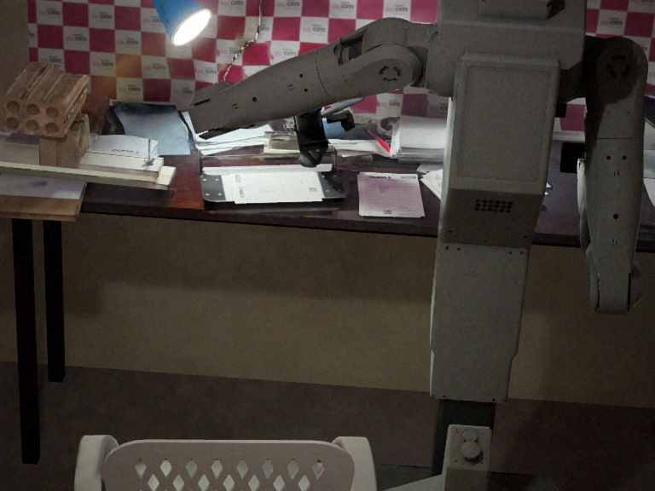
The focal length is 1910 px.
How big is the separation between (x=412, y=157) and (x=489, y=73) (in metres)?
1.110

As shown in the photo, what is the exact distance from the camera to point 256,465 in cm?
362.6

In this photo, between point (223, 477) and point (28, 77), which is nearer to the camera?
point (223, 477)

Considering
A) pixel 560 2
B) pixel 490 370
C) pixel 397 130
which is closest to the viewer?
pixel 560 2

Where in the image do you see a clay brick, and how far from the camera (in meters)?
(43,84), 4.298 meters

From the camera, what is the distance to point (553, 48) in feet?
11.388

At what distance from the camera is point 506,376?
13.237ft

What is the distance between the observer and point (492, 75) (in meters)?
3.498

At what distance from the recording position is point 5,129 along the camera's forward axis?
427.8 centimetres

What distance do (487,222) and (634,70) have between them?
0.408 m

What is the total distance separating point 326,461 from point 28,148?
122.0cm

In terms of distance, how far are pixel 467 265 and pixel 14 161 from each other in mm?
1135

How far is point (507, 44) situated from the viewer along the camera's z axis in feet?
11.395

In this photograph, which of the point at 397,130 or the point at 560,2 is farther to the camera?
the point at 397,130

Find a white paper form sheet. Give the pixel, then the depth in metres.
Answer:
(392,199), 4.428 metres

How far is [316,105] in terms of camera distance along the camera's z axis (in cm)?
380.5

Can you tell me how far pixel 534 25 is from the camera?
11.344 ft

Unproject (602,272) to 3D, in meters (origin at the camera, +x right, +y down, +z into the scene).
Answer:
(0.535, 0.052, 3.726)

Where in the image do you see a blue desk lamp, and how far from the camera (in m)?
[184, 13], 4.423 m

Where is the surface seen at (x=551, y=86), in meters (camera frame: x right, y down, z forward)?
(0.409, -0.291, 3.500)
